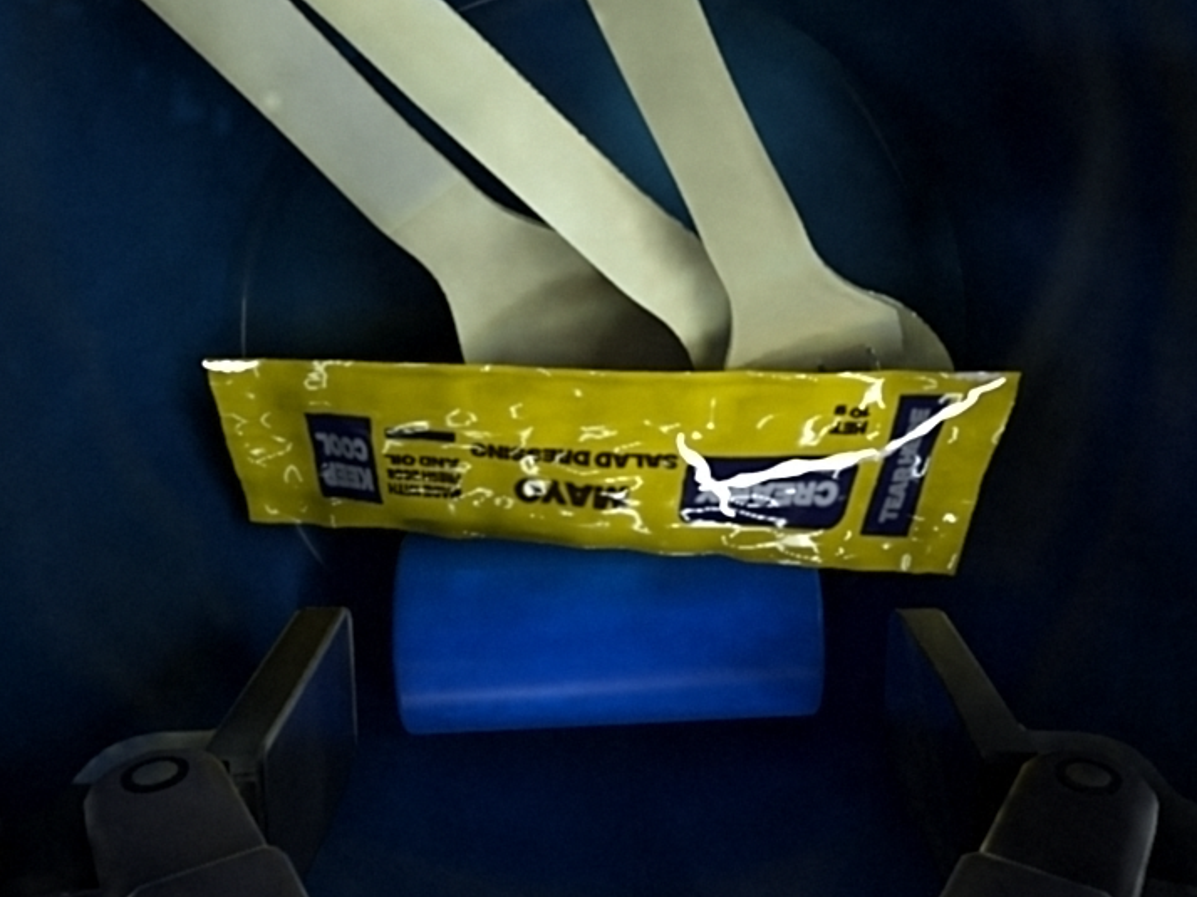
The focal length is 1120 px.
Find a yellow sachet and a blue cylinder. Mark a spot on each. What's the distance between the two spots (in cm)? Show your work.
Yellow sachet: at (813, 458), depth ~ 15.2 cm
Blue cylinder: at (545, 629), depth ~ 15.4 cm
Gap across the image ~ 4.4 cm
Depth gap = 15.4 - 15.2 = 0.2 cm
Total distance = sqrt(gap across the image**2 + depth gap**2) = sqrt(4.4**2 + 0.2**2) = 4.4 cm
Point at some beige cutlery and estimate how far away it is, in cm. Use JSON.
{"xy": [720, 171], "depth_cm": 12.6}
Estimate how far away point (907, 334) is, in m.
0.168
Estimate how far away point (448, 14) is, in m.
0.120
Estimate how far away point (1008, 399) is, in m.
0.148
